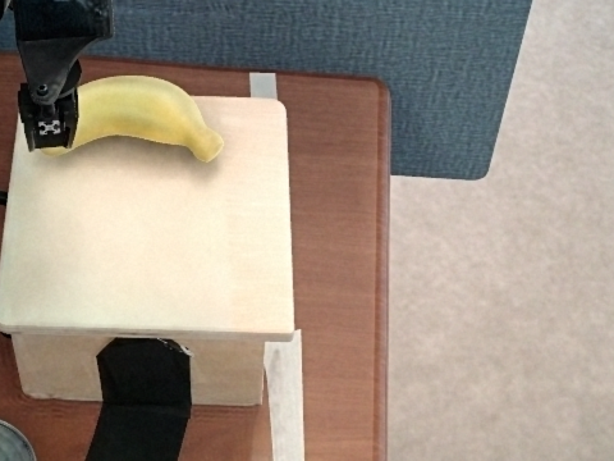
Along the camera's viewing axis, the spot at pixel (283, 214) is 0.875 meters out.
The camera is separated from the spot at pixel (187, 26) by 1.033 meters.
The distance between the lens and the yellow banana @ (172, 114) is 0.873 meters.
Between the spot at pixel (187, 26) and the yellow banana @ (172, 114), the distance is 0.173 meters.
